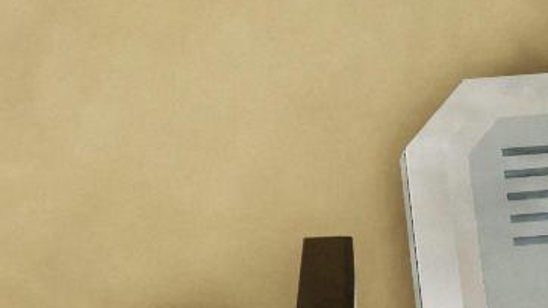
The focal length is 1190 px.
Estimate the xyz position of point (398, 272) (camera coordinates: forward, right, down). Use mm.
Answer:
(198, 21, 20)

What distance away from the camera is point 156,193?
202mm

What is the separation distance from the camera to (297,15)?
0.211 meters

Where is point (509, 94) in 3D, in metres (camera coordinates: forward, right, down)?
(0.184, 0.037, -0.009)

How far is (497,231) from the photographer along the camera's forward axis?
0.178m

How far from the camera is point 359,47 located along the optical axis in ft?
0.686

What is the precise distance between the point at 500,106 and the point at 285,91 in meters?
0.041

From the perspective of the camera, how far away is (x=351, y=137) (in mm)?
205

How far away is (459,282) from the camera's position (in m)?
0.176

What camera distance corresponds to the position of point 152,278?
198mm

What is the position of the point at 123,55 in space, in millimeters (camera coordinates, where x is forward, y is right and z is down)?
(209, -26, -17)

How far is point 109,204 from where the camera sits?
0.661 ft

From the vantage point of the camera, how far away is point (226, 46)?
20.9cm
